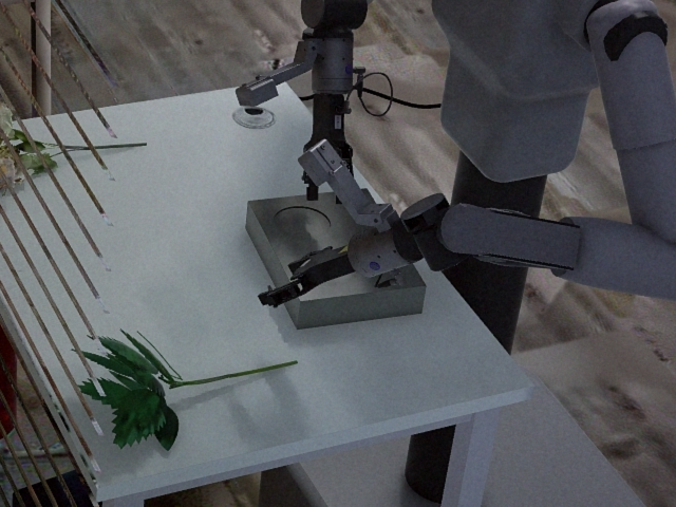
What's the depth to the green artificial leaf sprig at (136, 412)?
2.32 meters
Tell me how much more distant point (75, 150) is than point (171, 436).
0.48 meters
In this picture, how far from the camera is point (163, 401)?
2.36 meters
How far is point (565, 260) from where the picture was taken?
2.30 meters
